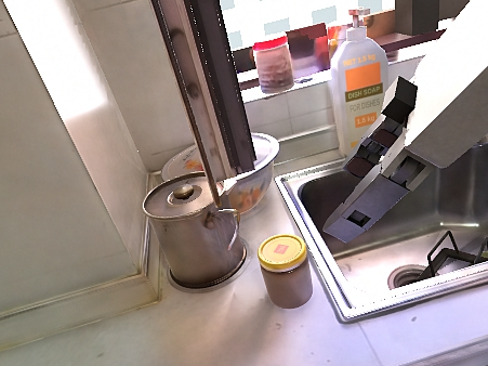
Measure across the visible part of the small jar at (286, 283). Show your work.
Real size ≈ 6.3 cm
Endpoints: (266, 288), (311, 279)
Size in pixels = √((311 - 266)² + (288 - 279)²) = 46 px
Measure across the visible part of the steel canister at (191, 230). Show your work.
Real size ≈ 13.1 cm
Endpoints: (156, 236), (240, 224)
Size in pixels = √((240 - 156)² + (236 - 224)²) = 85 px
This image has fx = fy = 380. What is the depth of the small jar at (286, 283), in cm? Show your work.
Depth = focal length · real size / size in pixels = 380 · 6.3 / 46 = 52.0 cm
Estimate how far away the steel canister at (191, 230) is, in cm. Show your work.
Depth = focal length · real size / size in pixels = 380 · 13.1 / 85 = 58.6 cm
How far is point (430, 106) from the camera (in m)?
0.329
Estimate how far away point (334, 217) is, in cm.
45.3
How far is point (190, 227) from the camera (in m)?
0.546
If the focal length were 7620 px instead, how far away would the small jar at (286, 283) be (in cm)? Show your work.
Depth = focal length · real size / size in pixels = 7620 · 6.3 / 46 = 1043.6 cm
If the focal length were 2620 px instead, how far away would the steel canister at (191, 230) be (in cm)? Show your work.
Depth = focal length · real size / size in pixels = 2620 · 13.1 / 85 = 403.8 cm
